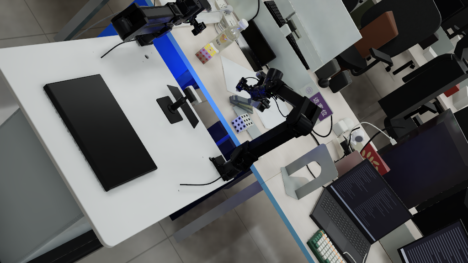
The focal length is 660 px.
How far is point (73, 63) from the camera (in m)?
2.196
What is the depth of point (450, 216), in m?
3.075
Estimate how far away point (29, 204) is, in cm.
217.9
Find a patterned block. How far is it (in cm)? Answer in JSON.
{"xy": [206, 53], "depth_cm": 278.3}
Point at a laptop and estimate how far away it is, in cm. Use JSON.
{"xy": [372, 212], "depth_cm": 298.6}
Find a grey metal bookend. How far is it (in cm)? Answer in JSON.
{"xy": [319, 154], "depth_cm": 275.3}
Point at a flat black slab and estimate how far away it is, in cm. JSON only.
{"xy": [96, 143], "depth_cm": 204.1}
